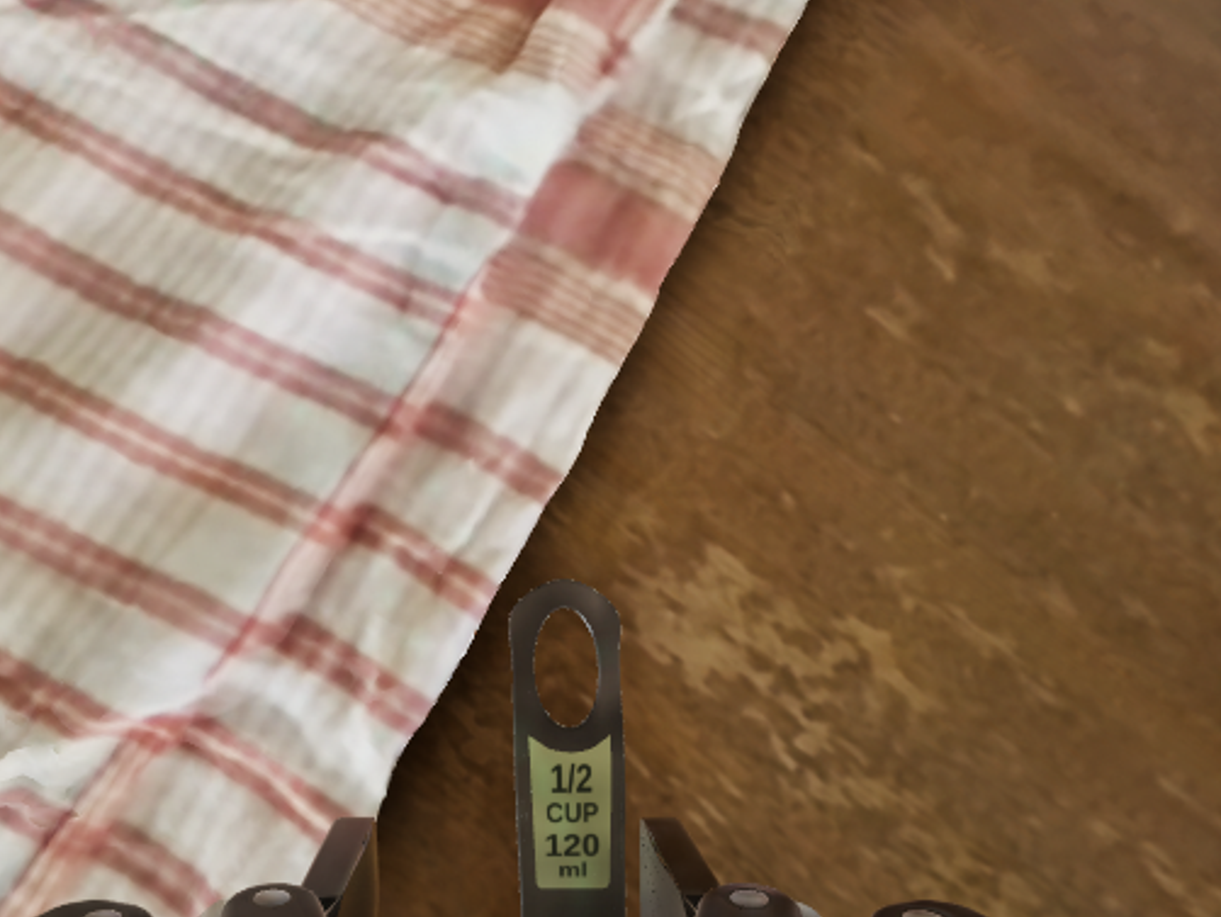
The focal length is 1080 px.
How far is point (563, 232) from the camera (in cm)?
26.3
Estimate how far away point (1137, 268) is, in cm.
26.6
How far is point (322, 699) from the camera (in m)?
0.23
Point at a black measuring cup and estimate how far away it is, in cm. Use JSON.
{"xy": [570, 833], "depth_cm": 20.4}
